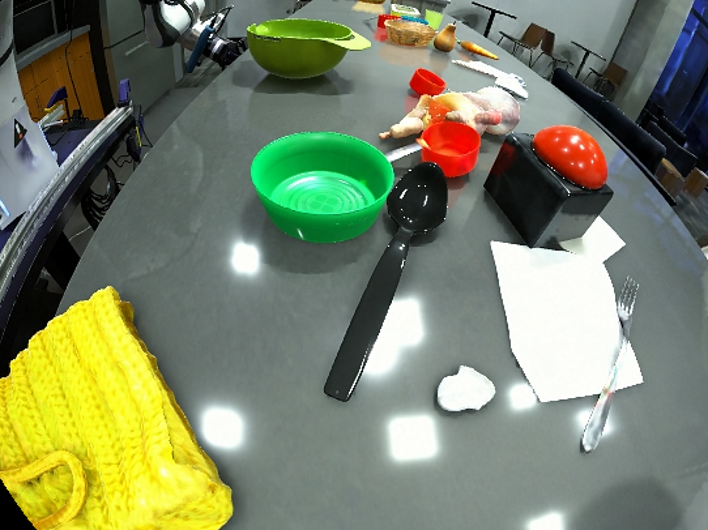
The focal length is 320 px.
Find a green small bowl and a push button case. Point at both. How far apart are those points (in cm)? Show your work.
Green small bowl: pixel (332, 174), depth ≈ 31.9 cm
Push button case: pixel (568, 180), depth ≈ 26.6 cm
Offset across the image ≈ 22.9 cm
Depth offset = 31.9 - 26.6 = 5.3 cm
Distance = √(offset across the image² + depth offset²) = √(22.9² + 5.3²) = 23.5 cm
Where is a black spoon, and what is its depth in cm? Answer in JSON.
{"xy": [418, 200], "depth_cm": 30.2}
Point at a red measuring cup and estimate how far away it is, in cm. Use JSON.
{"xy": [459, 142], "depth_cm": 38.9}
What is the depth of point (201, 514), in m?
0.094
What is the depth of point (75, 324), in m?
0.128
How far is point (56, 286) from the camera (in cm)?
88.7
